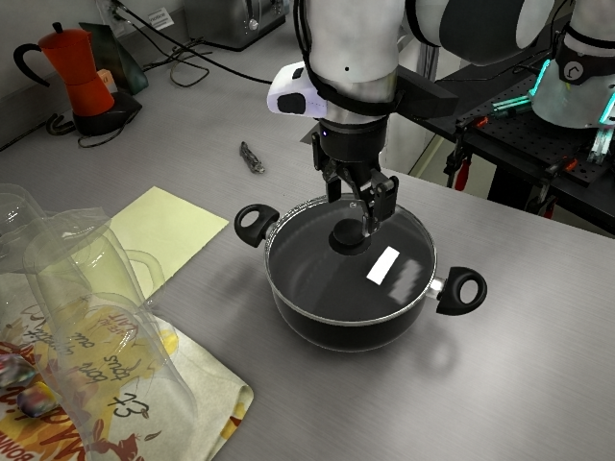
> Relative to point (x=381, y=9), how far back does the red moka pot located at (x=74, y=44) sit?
57.7 centimeters
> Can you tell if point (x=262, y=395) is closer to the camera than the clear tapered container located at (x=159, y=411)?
No
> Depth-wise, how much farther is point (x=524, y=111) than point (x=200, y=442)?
42.3 centimeters
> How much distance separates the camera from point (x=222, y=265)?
75.6 centimeters
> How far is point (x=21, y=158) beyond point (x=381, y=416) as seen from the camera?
45.1 centimeters
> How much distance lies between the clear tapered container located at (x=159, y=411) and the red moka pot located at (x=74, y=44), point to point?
82.1 centimeters
